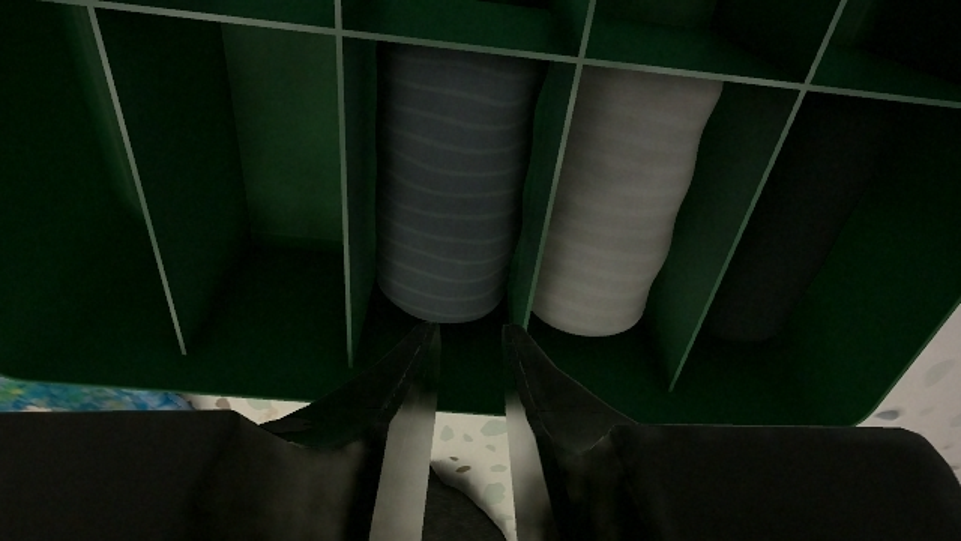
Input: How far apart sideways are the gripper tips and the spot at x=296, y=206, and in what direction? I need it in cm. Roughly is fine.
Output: Best guess: 8 centimetres left.
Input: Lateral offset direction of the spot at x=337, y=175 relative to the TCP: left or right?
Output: Left for the spot at x=337, y=175.
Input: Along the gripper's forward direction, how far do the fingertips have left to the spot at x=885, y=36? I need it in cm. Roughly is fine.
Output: The spot at x=885, y=36: 10 centimetres.
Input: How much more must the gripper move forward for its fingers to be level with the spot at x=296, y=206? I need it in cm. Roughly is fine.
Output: Around 9 centimetres forward.
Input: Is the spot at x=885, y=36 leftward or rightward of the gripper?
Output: Easy: right.
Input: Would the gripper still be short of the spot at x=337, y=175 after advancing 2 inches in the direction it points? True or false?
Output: True
